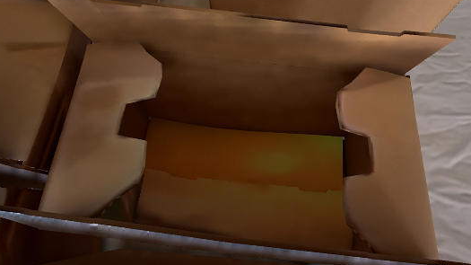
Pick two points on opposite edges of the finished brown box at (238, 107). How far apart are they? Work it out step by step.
Physical size ~ 10.0 cm
Edges: (223, 253), (249, 13)
Apparent size = sqrt((249 - 223)**2 + (253 - 13)**2) = 241 px
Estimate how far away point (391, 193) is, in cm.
16.4
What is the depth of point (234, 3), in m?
0.299
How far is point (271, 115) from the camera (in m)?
0.278
